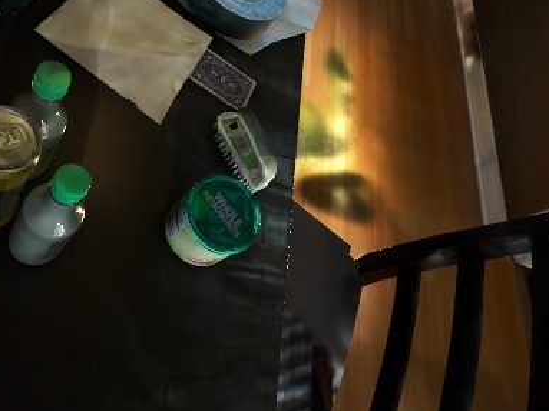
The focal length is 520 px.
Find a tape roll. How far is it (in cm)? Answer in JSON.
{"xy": [230, 9], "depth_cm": 68.9}
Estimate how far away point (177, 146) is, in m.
0.62
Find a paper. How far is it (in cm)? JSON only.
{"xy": [125, 15], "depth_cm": 65.4}
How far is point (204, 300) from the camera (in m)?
0.57
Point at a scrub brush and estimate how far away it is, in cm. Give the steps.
Pixel: (260, 155)
Edge pixels: (227, 111), (265, 187)
Span in pixels = √((265 - 227)² + (187 - 111)²) = 85 px
Physical span ≈ 10.7 cm
Distance from the camera = focal length · physical span / span in pixels = 520 · 10.7 / 85 = 65.5 cm
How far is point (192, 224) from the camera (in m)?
0.52
